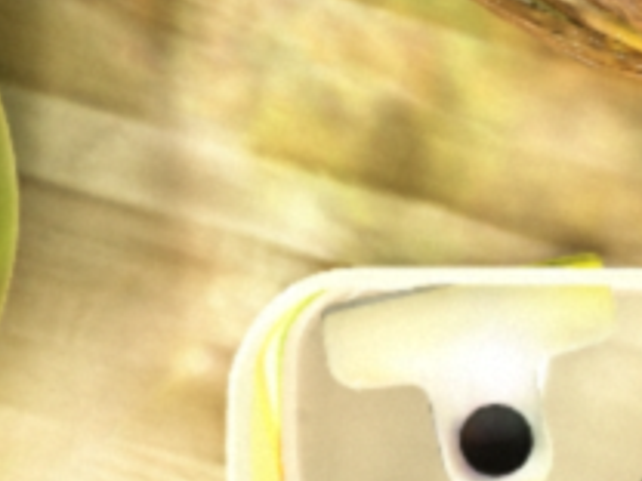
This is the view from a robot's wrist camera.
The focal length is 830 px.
how far is the spot at (615, 106) from the spot at (100, 238) in real life
A. 31.1 cm
B. 17.0 cm
B.
the depth at the spot at (452, 177)?
A. 12.7 cm
B. 27.2 cm
B.
Using depth, how far is the spot at (162, 158) from the spot at (483, 29)?
A. 6.2 cm
B. 3.6 cm
C. 10.9 cm
C.
Tell me how far into the scene the spot at (162, 158) sits, measured from the camera.
A. 27.6 cm
B. 13.4 cm
A.
Quick one: depth of the spot at (54, 396)?
A. 18.8 cm
B. 28.3 cm
C. 42.6 cm
B.
If you stretched a string from the spot at (54, 396) straight to the spot at (452, 177), how long would it be?
A. 28.9 cm
B. 15.2 cm
B.
From the camera's point of view, is the spot at (615, 106) more than 54 cm away?
A. No
B. Yes
A.
